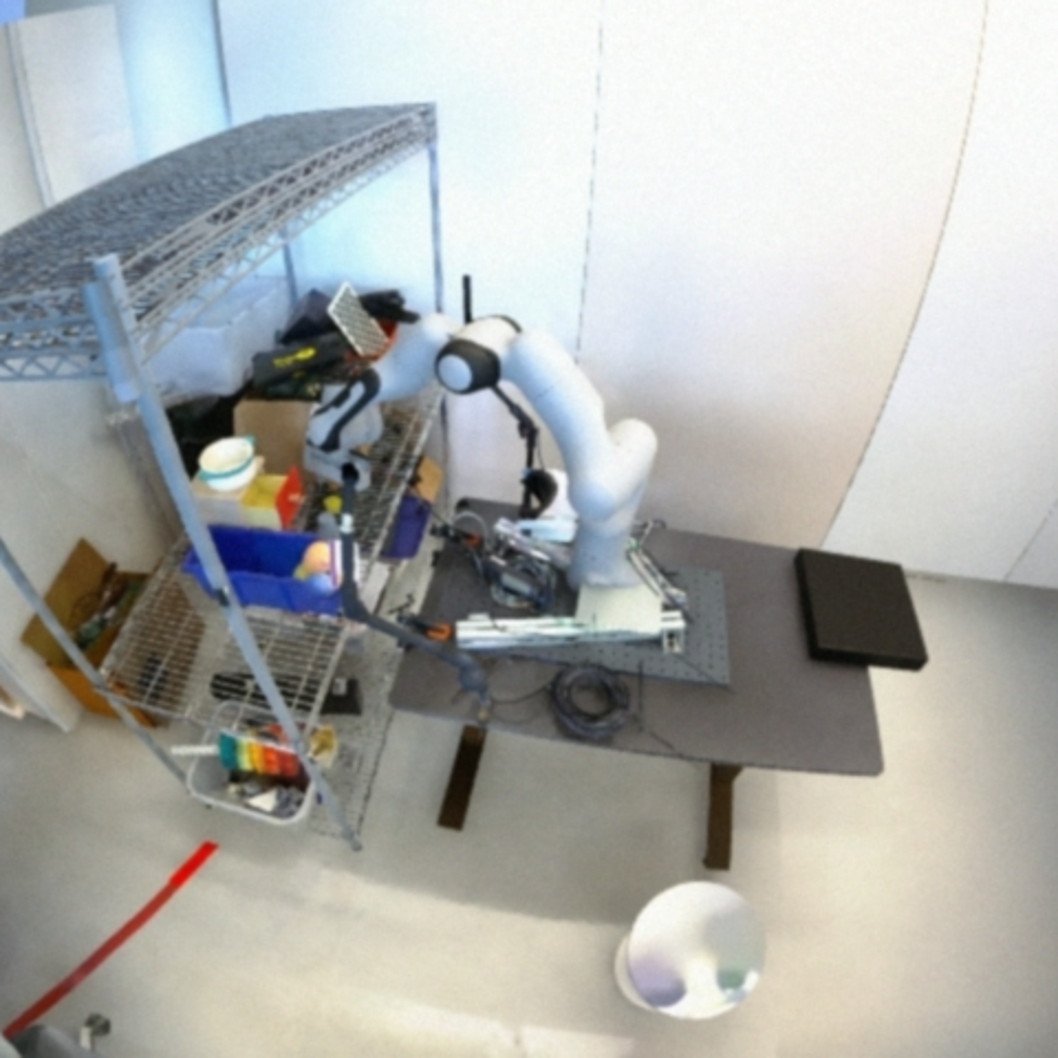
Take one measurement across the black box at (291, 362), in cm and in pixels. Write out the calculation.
Real size ≈ 25.3 cm
Edges: (253, 374), (341, 347)
Size in the image = sqrt((341 - 253)^2 + (374 - 347)^2) = 92 px
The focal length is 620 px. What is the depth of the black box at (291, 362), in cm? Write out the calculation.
Depth = focal length * real size / size in the image = 620 * 25.3 / 92 = 170.5 cm
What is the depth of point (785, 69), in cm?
119.5
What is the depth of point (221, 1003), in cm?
123.3
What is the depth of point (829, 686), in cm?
112.2
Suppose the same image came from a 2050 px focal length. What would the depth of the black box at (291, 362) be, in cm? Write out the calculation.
Depth = focal length * real size / size in the image = 2050 * 25.3 / 92 = 563.8 cm
